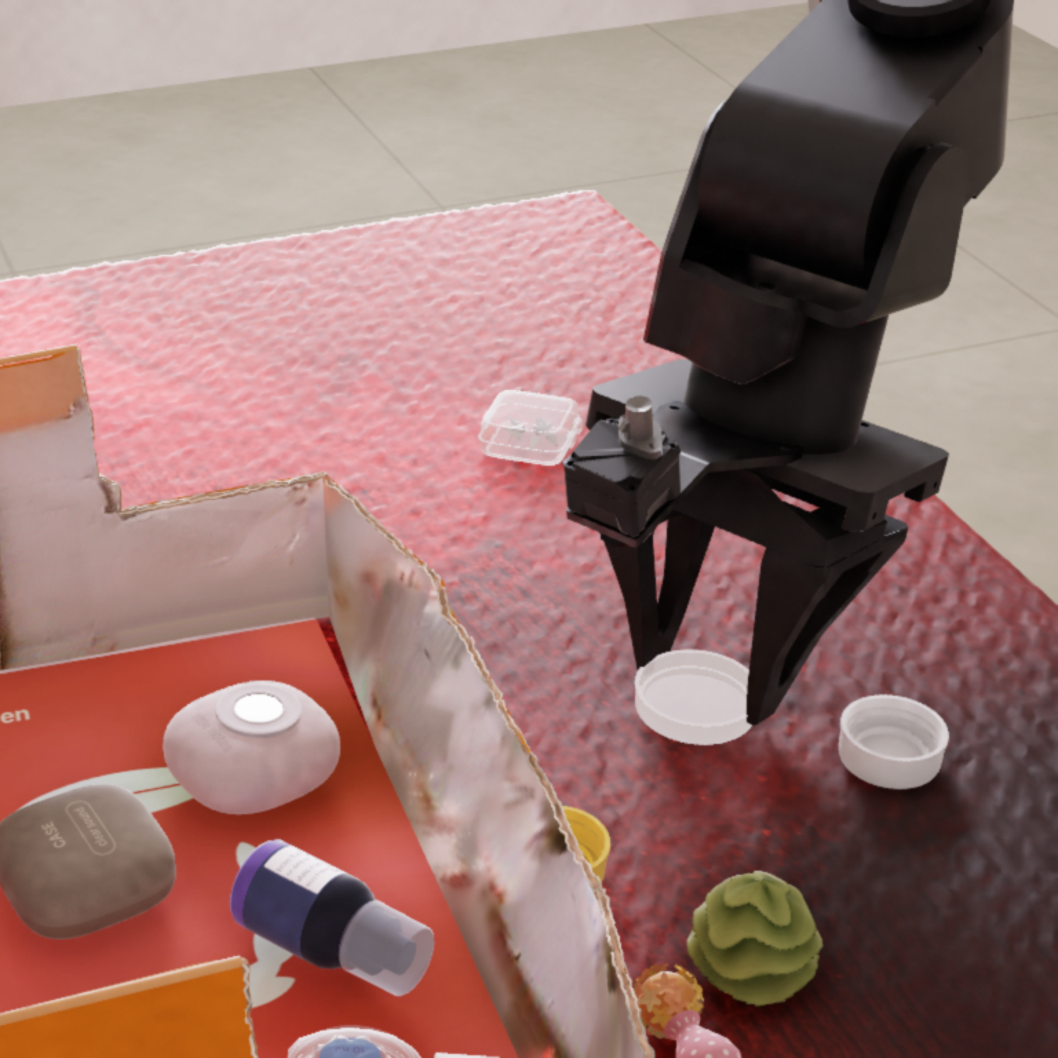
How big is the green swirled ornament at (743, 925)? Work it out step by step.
Actual size ≈ 3.7 cm
Edge pixels: (710, 892), (803, 986)
Apparent size = sqrt((803 - 710)^2 + (986 - 892)^2) = 132 px
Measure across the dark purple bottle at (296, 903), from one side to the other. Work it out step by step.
Actual size ≈ 2.7 cm
Edge pixels: (276, 944), (320, 859)
Apparent size = sqrt((320 - 276)^2 + (944 - 859)^2) = 96 px
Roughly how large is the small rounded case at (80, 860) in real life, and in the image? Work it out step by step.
Actual size ≈ 5.0 cm
Edge pixels: (4, 891), (160, 829)
Apparent size = sqrt((160 - 4)^2 + (891 - 829)^2) = 168 px
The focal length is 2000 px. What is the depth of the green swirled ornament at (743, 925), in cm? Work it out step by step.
Distance = focal length * actual size / apparent size = 2000 * 3.7 / 132 = 56.1 cm
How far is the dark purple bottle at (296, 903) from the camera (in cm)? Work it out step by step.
Distance = focal length * actual size / apparent size = 2000 * 2.7 / 96 = 56.2 cm
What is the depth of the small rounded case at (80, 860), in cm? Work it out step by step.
Distance = focal length * actual size / apparent size = 2000 * 5.0 / 168 = 59.5 cm
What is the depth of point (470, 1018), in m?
0.57
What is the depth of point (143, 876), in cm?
59.0
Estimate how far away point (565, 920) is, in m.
0.56
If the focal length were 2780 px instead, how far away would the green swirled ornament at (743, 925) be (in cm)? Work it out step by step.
Distance = focal length * actual size / apparent size = 2780 * 3.7 / 132 = 77.9 cm
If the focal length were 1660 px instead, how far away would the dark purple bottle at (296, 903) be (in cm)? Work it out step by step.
Distance = focal length * actual size / apparent size = 1660 * 2.7 / 96 = 46.7 cm
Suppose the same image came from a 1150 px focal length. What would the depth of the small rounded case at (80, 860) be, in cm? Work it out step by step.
Distance = focal length * actual size / apparent size = 1150 * 5.0 / 168 = 34.2 cm
